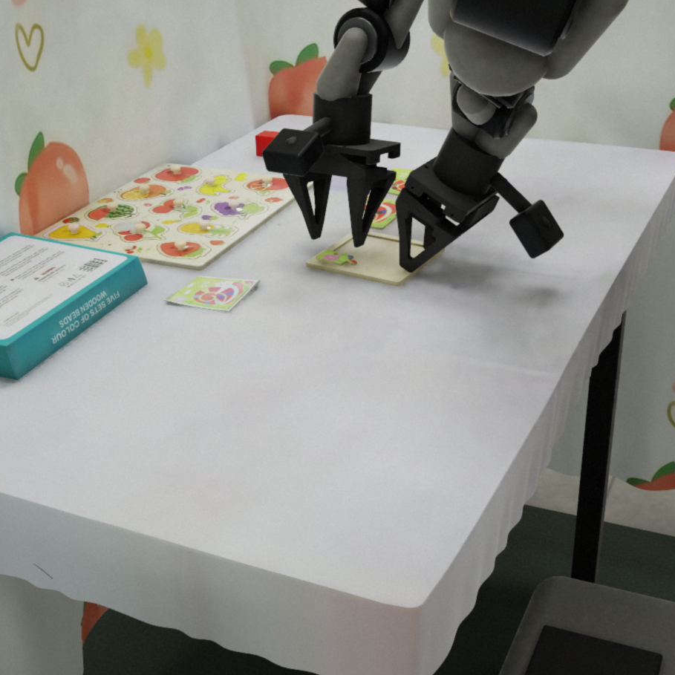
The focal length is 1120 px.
- nearer the camera? the beige fruit puzzle board at (286, 197) or point (85, 287)
= point (85, 287)
- Of point (340, 72) and point (59, 509), is the latter farther from the camera? Return a boolean.
= false
- What's the camera's distance to the small green snail card at (213, 287) in millimeters? Leave out the unit.
= 1080
- Distance from camera: which is greater, point (122, 197) or point (276, 488)?
= point (122, 197)
- Estimate how far from the lens point (157, 507) is. Use millimeters. Leave out the unit.
= 755
- what depth is point (613, 569) at
Use millimeters. Leave out the unit.
= 1852
- How long would a straight line from the small green snail card at (213, 287) to the beige fruit puzzle board at (286, 197) be in millimeters? Leave out the unit.
= 251
